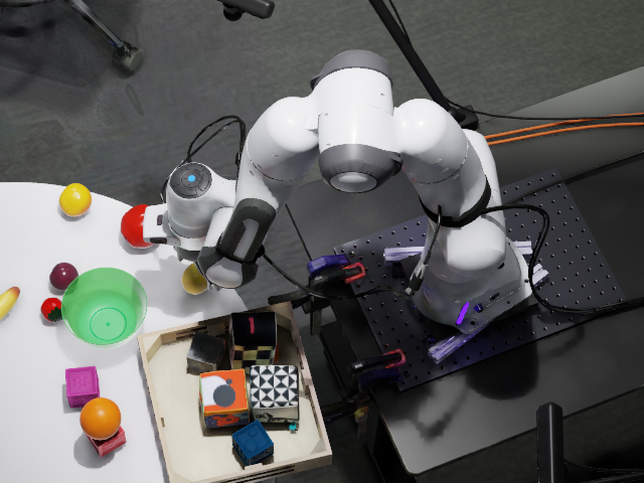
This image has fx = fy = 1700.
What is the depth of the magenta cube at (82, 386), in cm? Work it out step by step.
Real size ≈ 6.2 cm
Edges: (66, 388), (99, 385)
Size in the image = sqrt((99 - 66)^2 + (388 - 385)^2) = 33 px
Depth = focal length * real size / size in the image = 1700 * 6.2 / 33 = 319.4 cm
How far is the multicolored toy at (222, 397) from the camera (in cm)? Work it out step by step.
Real size ≈ 10.3 cm
Edges: (220, 370), (226, 426)
Size in the image = sqrt((226 - 220)^2 + (426 - 370)^2) = 56 px
Depth = focal length * real size / size in the image = 1700 * 10.3 / 56 = 312.7 cm
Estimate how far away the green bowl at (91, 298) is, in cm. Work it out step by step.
Real size ≈ 14.9 cm
Edges: (75, 336), (134, 277)
Size in the image = sqrt((134 - 75)^2 + (336 - 277)^2) = 83 px
Depth = focal length * real size / size in the image = 1700 * 14.9 / 83 = 305.2 cm
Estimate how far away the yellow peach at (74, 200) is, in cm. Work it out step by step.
Real size ≈ 6.3 cm
Edges: (63, 212), (87, 188)
Size in the image = sqrt((87 - 63)^2 + (212 - 188)^2) = 34 px
Depth = focal length * real size / size in the image = 1700 * 6.3 / 34 = 315.0 cm
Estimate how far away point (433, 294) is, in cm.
298.6
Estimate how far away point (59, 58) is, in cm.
423.4
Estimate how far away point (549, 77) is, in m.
4.238
